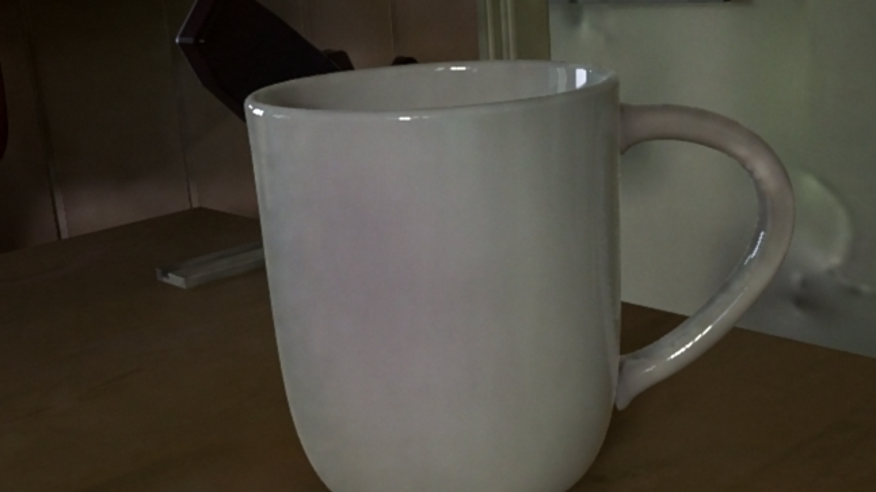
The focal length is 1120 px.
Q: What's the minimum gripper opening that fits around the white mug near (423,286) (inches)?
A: 4.6
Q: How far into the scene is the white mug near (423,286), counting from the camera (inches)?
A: 8.7
